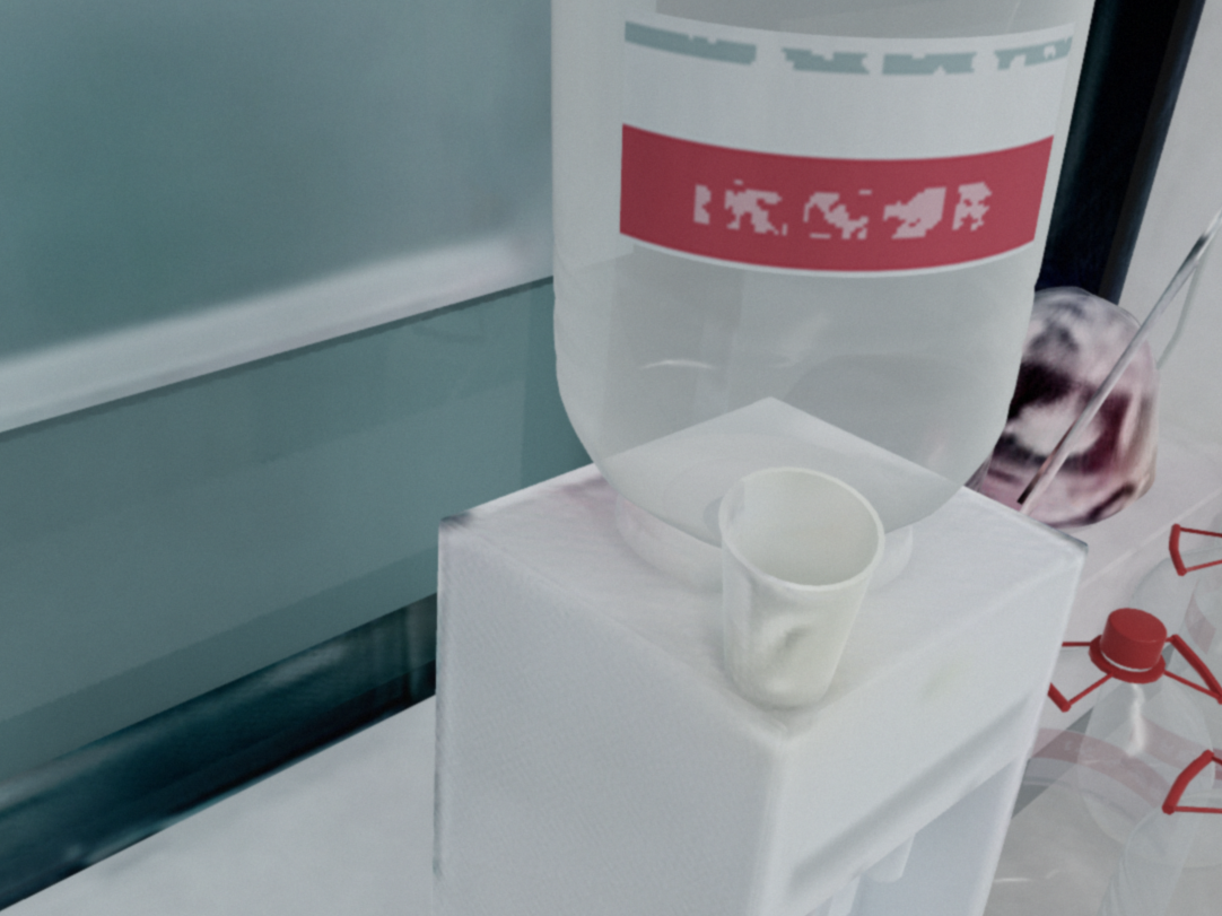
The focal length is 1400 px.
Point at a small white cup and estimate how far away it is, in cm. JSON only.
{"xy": [794, 611], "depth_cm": 64.4}
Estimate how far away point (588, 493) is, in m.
0.87
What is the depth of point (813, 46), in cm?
57.6
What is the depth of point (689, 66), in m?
0.59
